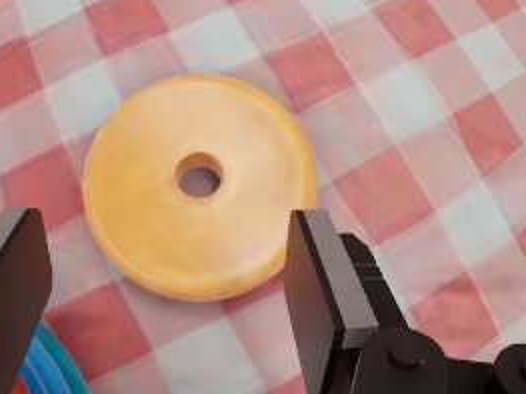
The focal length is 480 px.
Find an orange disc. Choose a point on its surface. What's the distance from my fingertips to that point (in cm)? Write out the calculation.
Where the fingertips would meet: at (163, 256), depth ≈ 9.8 cm
Orange disc: at (215, 255), depth ≈ 16.2 cm
Ahead = object depth - fingertip depth = 16.2 - 9.8 = 6.4 cm
Right of the fingertips ≈ 1.2 cm
Down from the fingertips ≈ 1.0 cm
Straight-line distance = √(ahead² + right² + down²) = √(6.4² + 1.2² + 1.0²) = 6.6 cm
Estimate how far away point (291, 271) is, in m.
0.10
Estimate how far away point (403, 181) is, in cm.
18.5
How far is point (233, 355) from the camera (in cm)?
16.7
